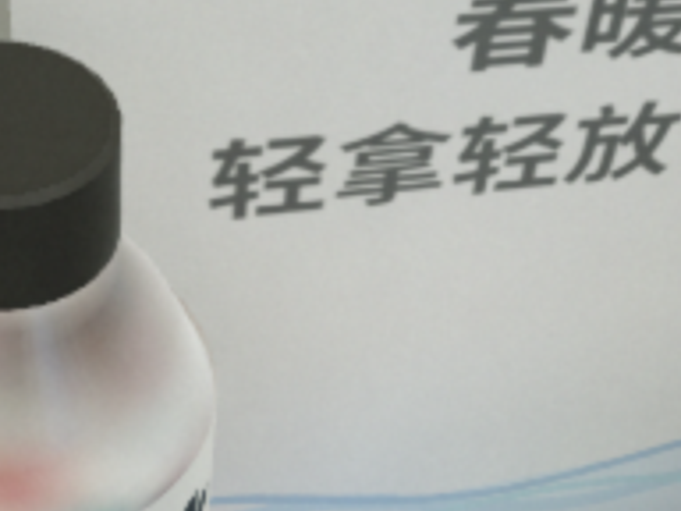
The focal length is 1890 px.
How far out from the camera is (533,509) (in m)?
0.473

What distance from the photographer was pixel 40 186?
0.260 m

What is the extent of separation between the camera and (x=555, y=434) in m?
0.441

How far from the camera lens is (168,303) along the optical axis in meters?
0.304

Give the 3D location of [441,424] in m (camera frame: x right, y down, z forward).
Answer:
(0.023, 0.038, 0.425)

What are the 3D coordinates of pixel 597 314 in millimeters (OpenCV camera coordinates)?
(55, 13, 401)

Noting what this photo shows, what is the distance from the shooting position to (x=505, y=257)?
0.379m

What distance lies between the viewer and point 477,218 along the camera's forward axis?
368 millimetres

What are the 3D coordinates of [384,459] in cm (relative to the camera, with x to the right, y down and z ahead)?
(1.0, 4.7, 43.3)

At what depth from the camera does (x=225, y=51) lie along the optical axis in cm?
32.0

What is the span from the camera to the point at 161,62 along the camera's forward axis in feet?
1.043

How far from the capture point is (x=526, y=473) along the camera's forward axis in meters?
0.455
